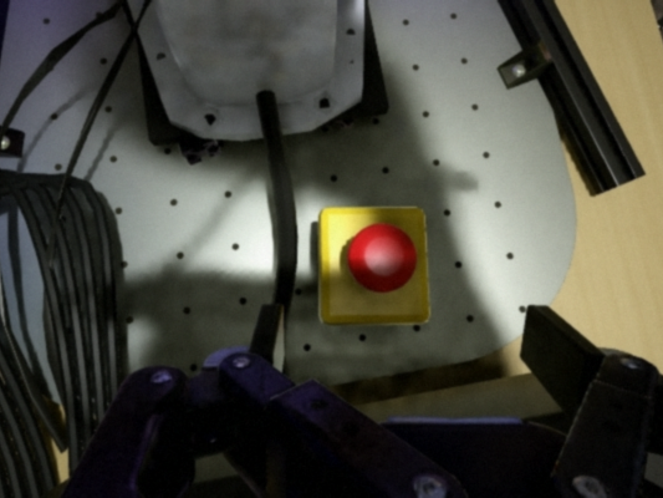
Please tell me the depth of the emergency stop button located at (380, 275) as seen from the camera. In centimetres, please. 22.9
Please tell me the depth of the point at (403, 361) as seen from the camera. In centimetres, please. 31.3
Please tell me the depth of the point at (62, 117) as seen from the camera. In centimetres, please. 32.9
